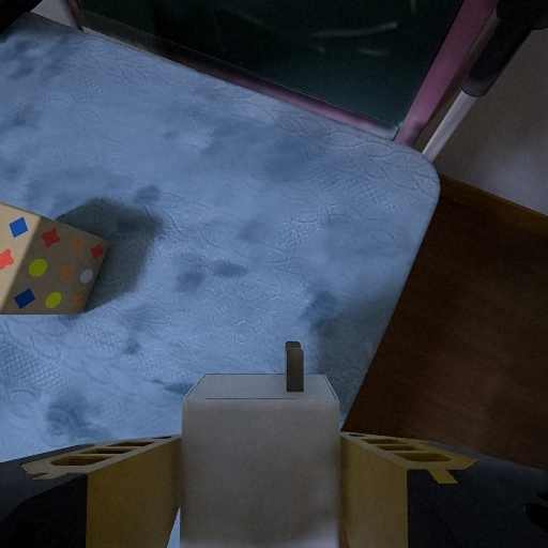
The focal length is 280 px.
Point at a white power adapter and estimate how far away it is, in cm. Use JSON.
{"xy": [264, 492], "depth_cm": 8.9}
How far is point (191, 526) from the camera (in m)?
0.088
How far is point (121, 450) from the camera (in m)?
0.075
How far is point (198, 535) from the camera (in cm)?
8.8
